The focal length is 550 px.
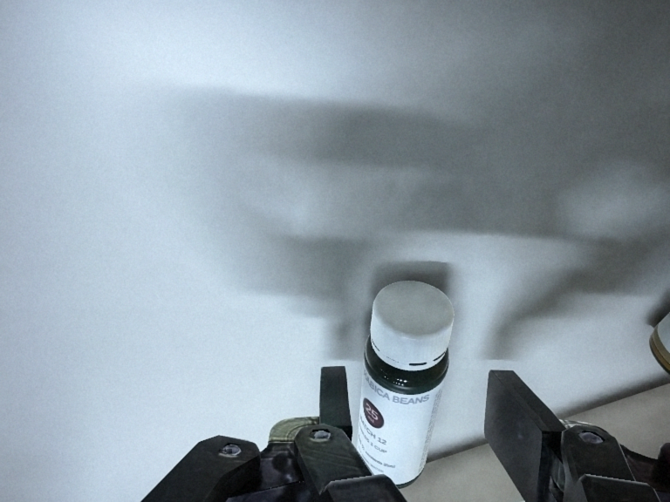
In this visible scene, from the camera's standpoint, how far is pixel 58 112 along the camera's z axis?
0.390ft

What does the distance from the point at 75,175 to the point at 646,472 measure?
0.14 m

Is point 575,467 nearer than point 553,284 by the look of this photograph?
Yes

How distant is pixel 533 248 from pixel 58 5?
12.4cm

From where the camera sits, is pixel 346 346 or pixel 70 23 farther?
pixel 346 346

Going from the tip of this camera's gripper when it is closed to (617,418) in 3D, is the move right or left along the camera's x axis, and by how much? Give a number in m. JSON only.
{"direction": "right", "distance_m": 0.073}

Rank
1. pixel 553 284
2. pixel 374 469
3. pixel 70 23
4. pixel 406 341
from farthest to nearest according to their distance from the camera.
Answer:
1. pixel 374 469
2. pixel 553 284
3. pixel 406 341
4. pixel 70 23

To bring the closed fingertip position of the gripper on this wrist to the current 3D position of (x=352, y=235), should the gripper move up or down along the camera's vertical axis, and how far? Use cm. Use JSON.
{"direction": "up", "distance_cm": 4.8}

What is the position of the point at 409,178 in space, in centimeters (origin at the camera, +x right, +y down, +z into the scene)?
(1.8, -1.8, 13.3)

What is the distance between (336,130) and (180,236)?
50 mm

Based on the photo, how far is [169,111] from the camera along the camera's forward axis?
0.12m

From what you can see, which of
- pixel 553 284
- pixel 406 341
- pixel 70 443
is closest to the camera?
pixel 406 341

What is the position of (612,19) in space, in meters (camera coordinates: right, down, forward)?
(0.056, -0.046, 0.110)

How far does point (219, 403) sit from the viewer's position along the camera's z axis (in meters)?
0.19

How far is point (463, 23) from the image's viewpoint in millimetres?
110

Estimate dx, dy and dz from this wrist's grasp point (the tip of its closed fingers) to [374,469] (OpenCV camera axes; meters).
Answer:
(-0.011, 0.028, 0.015)

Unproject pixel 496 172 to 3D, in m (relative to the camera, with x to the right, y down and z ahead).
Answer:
(0.039, -0.019, 0.133)

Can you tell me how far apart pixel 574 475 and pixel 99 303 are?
5.01 inches

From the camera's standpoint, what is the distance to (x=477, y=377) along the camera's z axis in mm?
186

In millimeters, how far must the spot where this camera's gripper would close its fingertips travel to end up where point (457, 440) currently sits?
60

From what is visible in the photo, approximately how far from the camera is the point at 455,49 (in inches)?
4.45

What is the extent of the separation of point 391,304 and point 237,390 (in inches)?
2.82

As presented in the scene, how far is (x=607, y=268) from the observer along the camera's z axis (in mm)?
155

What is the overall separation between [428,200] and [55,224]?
0.308ft

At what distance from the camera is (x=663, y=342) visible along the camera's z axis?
0.519 feet

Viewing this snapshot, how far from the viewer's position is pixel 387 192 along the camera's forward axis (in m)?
0.14

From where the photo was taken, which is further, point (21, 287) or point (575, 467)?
point (21, 287)
